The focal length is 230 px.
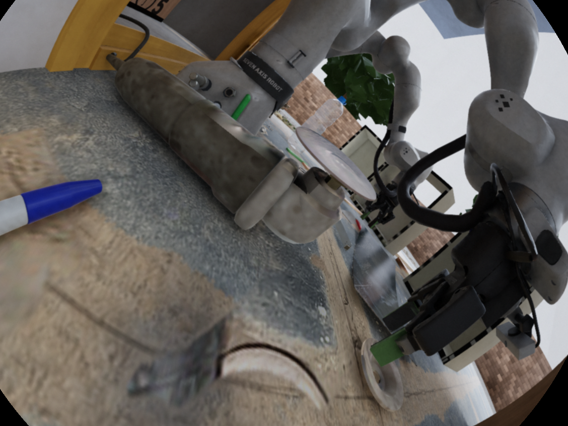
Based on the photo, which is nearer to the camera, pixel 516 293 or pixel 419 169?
pixel 516 293

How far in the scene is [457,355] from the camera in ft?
1.59

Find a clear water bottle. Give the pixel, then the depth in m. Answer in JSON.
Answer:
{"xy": [326, 117], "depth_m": 0.892}

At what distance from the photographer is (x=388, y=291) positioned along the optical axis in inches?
20.55

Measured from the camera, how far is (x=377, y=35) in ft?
1.97

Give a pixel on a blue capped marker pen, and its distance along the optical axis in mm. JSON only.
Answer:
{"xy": [19, 216], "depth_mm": 52}

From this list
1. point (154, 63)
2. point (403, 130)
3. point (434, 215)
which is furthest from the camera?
point (403, 130)

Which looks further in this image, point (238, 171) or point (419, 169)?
point (419, 169)

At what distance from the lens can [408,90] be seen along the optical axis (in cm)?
64.6

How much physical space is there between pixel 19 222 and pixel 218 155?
0.16 m

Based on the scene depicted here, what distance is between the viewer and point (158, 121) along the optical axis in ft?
0.61

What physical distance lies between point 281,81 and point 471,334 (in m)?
1.17

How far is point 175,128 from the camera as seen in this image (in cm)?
18.5

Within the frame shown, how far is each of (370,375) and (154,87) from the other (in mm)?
360

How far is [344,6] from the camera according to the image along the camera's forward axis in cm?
23.0

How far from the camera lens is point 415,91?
64.0cm

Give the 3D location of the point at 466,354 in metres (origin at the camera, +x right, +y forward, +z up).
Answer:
(0.632, 0.498, -0.490)

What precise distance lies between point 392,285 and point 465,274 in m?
0.49

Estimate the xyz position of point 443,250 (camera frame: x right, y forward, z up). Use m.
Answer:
(0.668, 0.786, -0.164)
